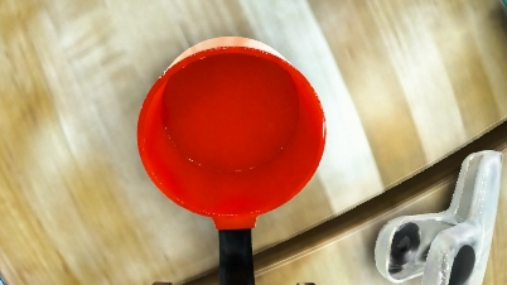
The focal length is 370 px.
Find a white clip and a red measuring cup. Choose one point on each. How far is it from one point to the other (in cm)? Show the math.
White clip: at (458, 270), depth: about 12.4 cm
Red measuring cup: at (222, 116), depth: about 14.7 cm
Difference across the image: about 11.4 cm
Depth difference = 14.7 - 12.4 = 2.3 cm
Distance = sqrt(difference across the image^2 + depth difference^2) = sqrt(11.4^2 + 2.3^2) = 11.6 cm
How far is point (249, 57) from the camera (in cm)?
13.8
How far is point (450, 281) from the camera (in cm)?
12.3
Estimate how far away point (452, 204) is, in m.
0.16
